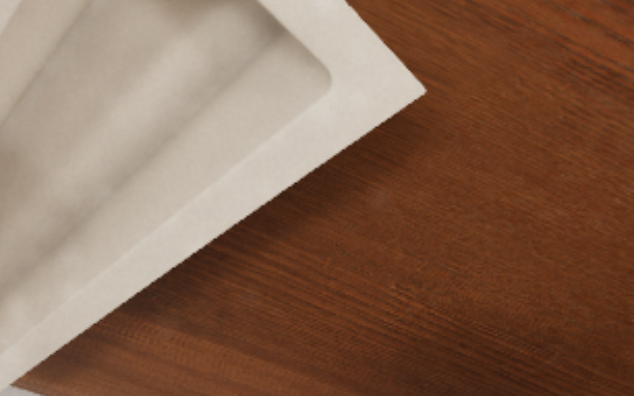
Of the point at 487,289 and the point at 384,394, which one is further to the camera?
the point at 384,394

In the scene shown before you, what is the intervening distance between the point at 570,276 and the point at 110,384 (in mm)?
302

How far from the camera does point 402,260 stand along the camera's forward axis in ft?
0.897

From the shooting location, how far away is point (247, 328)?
1.059 feet

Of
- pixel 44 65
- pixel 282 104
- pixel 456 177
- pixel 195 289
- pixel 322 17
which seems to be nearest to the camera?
pixel 322 17

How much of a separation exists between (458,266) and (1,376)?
24.7 centimetres

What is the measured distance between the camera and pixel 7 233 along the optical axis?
0.284 meters

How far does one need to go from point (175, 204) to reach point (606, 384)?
270mm

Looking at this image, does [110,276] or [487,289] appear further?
[487,289]

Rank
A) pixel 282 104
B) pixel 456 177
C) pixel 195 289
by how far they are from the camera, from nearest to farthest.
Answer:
pixel 282 104
pixel 456 177
pixel 195 289

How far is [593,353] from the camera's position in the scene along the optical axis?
30.9 cm

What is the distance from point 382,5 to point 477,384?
239 millimetres

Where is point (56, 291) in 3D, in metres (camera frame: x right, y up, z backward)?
(-0.121, -0.043, -0.255)

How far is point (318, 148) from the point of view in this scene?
0.570 feet

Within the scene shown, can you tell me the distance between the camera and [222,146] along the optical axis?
194 mm

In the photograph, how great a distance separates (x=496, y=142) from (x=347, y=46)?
98 millimetres

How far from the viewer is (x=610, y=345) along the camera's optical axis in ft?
0.993

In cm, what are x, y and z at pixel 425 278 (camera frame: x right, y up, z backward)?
(5.3, -4.0, -28.1)

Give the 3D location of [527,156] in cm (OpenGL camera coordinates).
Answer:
(8.1, 1.5, -22.9)

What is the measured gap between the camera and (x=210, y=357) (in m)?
0.348

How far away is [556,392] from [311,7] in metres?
0.290

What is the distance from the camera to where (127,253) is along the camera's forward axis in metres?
0.216

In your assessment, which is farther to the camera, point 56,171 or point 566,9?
point 56,171
